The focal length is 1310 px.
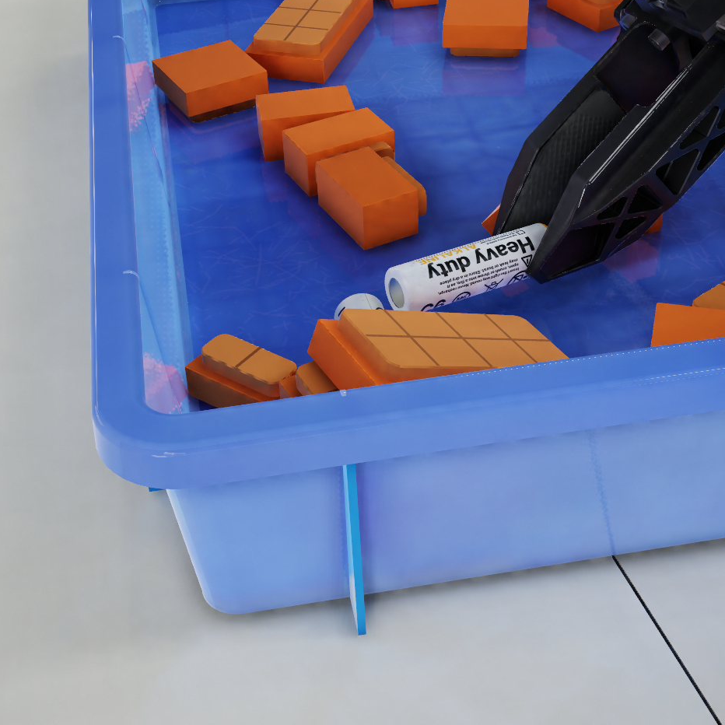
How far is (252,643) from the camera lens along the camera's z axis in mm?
288

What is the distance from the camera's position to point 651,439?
0.277 metres

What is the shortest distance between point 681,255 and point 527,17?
148 millimetres

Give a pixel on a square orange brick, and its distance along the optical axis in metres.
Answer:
(194, 72), 0.469 metres

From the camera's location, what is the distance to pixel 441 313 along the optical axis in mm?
330

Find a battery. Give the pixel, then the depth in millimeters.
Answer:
(408,283), 346 millimeters

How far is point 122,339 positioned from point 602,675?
123 millimetres

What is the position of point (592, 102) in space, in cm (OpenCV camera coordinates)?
(6.4, -7.2, 36.3)

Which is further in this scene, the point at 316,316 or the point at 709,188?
the point at 709,188

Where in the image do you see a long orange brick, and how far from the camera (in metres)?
(314, 48), 0.486 metres

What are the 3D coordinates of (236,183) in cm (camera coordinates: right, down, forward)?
(-4.2, -5.9, 43.4)

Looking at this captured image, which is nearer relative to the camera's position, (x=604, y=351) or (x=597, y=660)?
(x=597, y=660)

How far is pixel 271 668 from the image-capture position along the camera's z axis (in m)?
0.283

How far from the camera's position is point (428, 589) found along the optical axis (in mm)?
298

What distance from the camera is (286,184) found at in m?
0.433

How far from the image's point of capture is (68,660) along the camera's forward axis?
28.7 cm

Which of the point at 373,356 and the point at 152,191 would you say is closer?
the point at 373,356

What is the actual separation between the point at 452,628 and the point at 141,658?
0.069m

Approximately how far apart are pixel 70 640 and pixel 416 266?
132 mm

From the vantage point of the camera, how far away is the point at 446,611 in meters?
0.293
